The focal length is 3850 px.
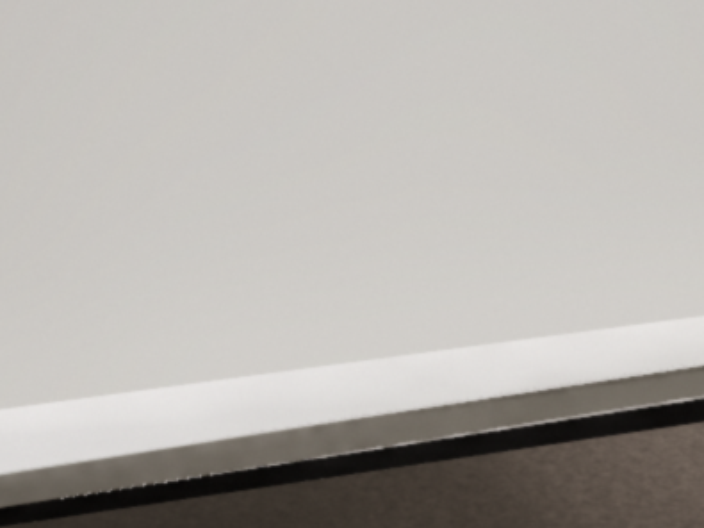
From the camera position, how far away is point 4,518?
7.271 feet

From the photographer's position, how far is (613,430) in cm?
232.4

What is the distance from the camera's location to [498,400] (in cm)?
222.6

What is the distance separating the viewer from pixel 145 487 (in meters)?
2.235

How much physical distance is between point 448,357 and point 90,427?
22.0 centimetres

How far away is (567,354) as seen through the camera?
2.258 metres

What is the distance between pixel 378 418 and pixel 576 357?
132 millimetres

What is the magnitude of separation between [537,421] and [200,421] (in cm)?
20.4

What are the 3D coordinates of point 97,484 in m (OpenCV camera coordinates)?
(-0.143, 0.124, 2.164)

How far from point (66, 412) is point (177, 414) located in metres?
0.063

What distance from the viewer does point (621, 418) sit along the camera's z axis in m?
2.320

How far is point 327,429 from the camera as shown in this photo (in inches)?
86.44

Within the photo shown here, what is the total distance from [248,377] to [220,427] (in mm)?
48

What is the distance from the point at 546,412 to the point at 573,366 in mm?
32

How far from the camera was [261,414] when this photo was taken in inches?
86.34

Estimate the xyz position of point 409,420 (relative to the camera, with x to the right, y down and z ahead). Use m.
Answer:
(0.033, 0.090, 2.212)

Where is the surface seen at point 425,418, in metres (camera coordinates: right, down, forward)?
(0.042, 0.089, 2.216)

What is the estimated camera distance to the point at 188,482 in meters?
2.243
